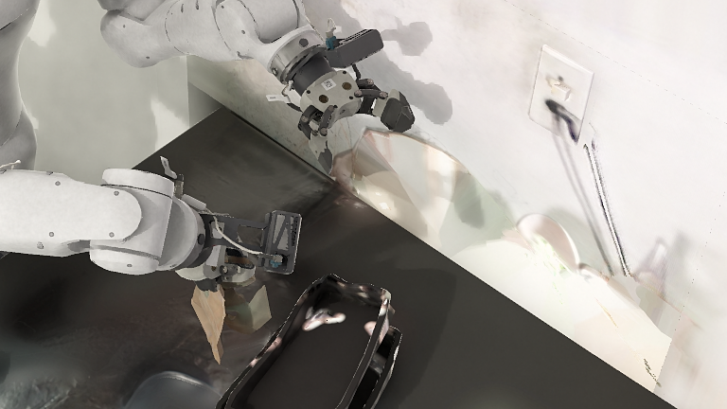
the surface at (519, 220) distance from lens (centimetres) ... 194
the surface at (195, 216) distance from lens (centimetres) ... 153
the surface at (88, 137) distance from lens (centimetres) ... 267
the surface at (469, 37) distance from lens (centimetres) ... 180
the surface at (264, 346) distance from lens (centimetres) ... 190
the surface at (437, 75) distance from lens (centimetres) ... 189
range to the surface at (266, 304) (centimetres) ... 177
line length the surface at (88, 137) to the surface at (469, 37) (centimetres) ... 110
